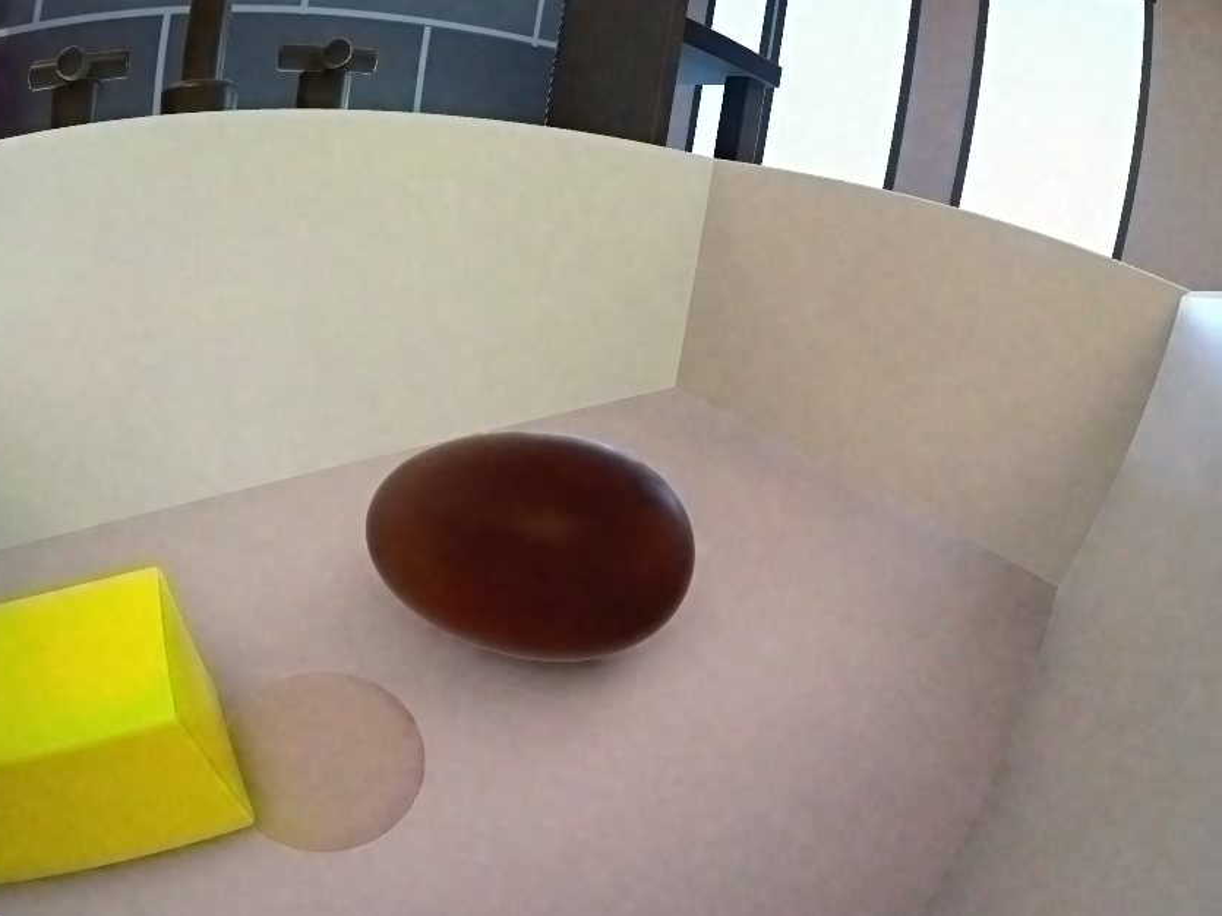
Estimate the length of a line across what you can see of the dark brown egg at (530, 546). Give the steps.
True size ≈ 3.6 cm
Opposite edges: (530, 431), (530, 659)
Size in the image = 659 - 431 = 228 px
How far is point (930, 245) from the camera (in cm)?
14.3
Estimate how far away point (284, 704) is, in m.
0.071
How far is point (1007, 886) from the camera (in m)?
0.035
